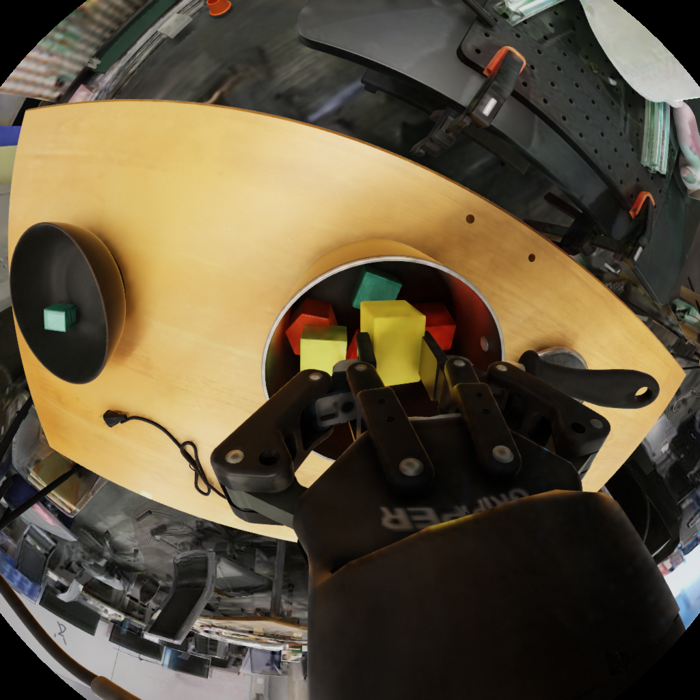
Comparing pixel (629, 545) and the power cord seen at (110, 416), the smaller distance from the camera belongs to pixel (629, 545).
The distance from the camera to the green block seen at (63, 314) is 22.0 cm.
Between the black bowl seen at (78, 268) and pixel (379, 61), the one that lies farther from the camera is the black bowl seen at (78, 268).
Pixel (661, 316) is at a depth of 69.5 cm.
The hexagonal block seen at (308, 307) is at a depth of 24.3 cm.
The power cord seen at (110, 416) and the hexagonal block seen at (308, 307) sit about 32.4 cm from each other.
The image puts pixel (451, 340) at a depth of 25.0 cm.
From where the picture was taken, pixel (652, 396) is about 15.9 cm away.
